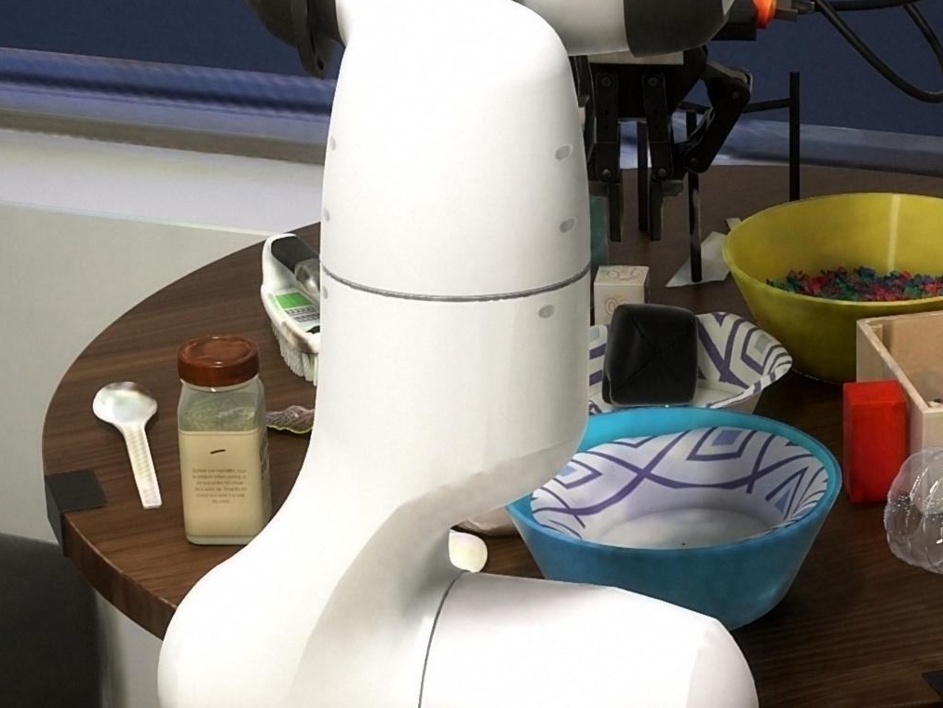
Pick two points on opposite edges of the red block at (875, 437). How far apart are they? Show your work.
Actual span ≈ 6.5 cm
Endpoints: (875, 381), (875, 502)
Apparent span = 502 - 381 = 121 px
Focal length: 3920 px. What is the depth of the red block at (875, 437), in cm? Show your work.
Distance from the camera = focal length · actual span / apparent span = 3920 · 6.5 / 121 = 210.6 cm
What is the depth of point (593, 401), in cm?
226.3
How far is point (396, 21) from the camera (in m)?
1.55
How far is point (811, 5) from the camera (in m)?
2.05
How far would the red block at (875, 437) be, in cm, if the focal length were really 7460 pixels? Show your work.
Distance from the camera = focal length · actual span / apparent span = 7460 · 6.5 / 121 = 400.7 cm
